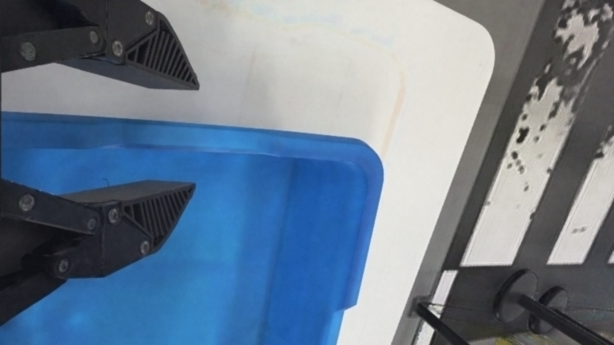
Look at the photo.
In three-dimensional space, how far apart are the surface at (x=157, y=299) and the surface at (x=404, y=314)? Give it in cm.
159.8 centimetres
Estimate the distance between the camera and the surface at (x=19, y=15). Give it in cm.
10.3 centimetres
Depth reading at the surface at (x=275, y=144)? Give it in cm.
20.6 centimetres
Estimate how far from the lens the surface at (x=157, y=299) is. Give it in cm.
28.6 centimetres
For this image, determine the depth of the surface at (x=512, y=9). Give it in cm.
139.0 centimetres
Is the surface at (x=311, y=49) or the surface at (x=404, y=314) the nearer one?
the surface at (x=311, y=49)
